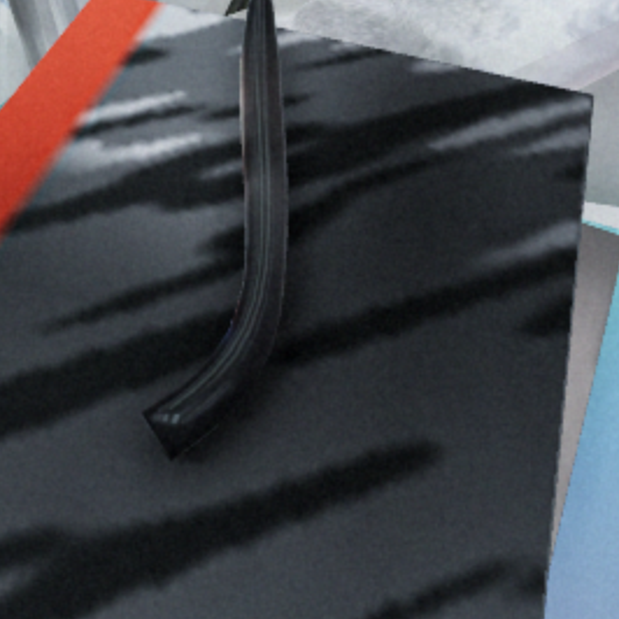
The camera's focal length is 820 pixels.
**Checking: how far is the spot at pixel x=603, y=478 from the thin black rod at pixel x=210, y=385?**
0.101 m.

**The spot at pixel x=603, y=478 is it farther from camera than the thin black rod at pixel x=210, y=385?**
Yes.

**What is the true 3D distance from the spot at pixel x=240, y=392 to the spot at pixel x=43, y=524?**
0.038 m.

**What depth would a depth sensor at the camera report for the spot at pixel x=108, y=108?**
0.200 m.

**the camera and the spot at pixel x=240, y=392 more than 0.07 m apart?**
Yes.

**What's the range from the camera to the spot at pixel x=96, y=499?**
0.147 m.

